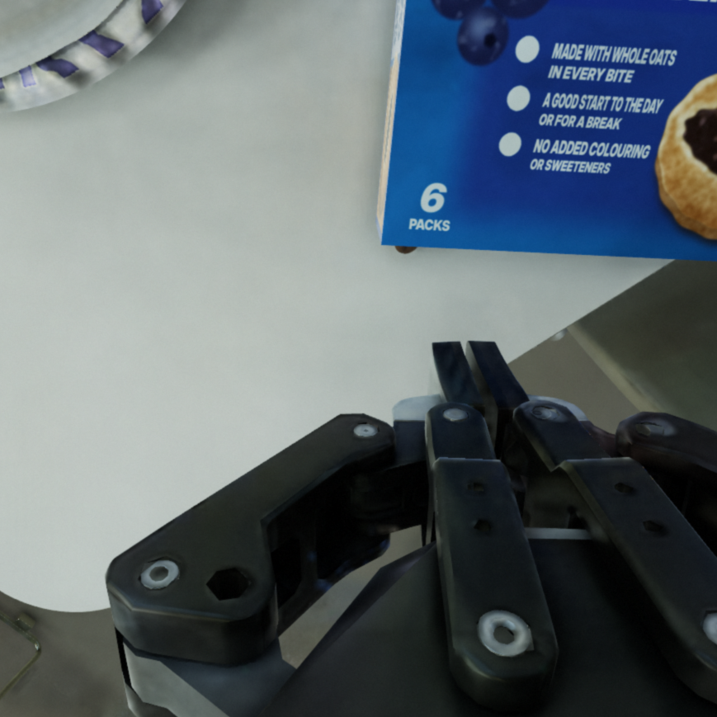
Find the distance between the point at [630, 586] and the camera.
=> Approximately 0.081 m.
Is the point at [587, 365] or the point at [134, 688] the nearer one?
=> The point at [134, 688].
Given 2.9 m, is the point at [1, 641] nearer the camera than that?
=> Yep.
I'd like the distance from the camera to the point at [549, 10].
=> Approximately 0.152 m.
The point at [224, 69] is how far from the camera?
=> Approximately 0.189 m.
